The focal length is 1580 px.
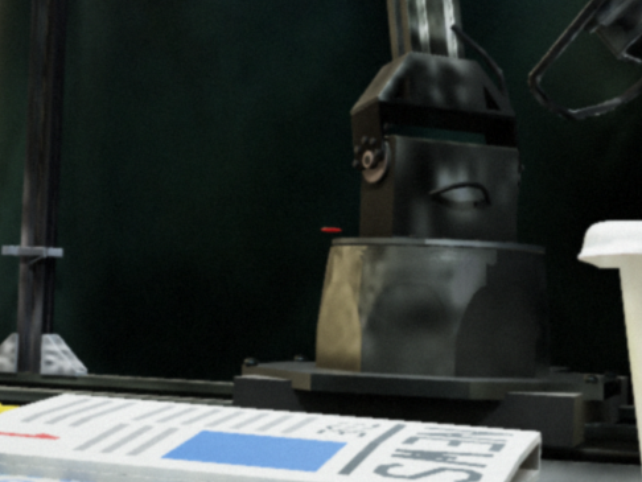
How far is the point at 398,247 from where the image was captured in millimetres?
867

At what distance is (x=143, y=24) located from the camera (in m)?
1.126

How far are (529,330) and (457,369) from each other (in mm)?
51

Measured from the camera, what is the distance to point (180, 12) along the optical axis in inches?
44.01

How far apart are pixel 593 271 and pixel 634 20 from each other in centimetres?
36.8

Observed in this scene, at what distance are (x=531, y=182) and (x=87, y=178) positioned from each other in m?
0.319

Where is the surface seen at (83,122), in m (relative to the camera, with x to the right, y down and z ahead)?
(-0.174, -0.087, 1.152)

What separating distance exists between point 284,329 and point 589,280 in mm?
212

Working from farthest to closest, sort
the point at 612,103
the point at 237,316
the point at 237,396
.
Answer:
1. the point at 237,316
2. the point at 237,396
3. the point at 612,103

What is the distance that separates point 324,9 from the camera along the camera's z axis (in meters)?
1.124

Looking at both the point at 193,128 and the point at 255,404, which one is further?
the point at 193,128

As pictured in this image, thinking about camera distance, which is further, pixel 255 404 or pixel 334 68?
pixel 334 68

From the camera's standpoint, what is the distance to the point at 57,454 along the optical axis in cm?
38.3

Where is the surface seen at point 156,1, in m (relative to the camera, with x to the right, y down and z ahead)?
(-0.117, -0.171, 1.123)

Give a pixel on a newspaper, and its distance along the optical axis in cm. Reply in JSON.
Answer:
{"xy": [287, 462], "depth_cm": 38.1}

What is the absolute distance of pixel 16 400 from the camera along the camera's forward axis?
3.088ft

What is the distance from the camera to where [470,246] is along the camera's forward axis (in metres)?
0.866

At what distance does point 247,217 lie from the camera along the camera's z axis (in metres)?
1.111
